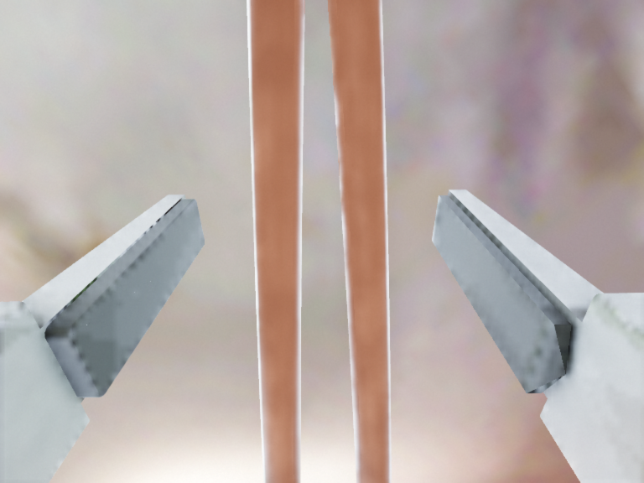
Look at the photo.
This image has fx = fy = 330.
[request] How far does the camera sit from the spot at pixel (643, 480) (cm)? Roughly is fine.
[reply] Approx. 3 centimetres.
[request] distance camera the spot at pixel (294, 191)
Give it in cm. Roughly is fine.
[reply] Approx. 7 centimetres.
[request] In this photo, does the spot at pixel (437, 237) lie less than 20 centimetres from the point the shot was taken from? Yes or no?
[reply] Yes.
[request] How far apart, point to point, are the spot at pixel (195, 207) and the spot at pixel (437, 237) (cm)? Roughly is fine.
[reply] Approx. 6 centimetres.
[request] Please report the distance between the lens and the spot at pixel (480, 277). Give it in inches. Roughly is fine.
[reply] Approx. 2 inches.
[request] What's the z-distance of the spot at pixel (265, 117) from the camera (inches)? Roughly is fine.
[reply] Approx. 3 inches.
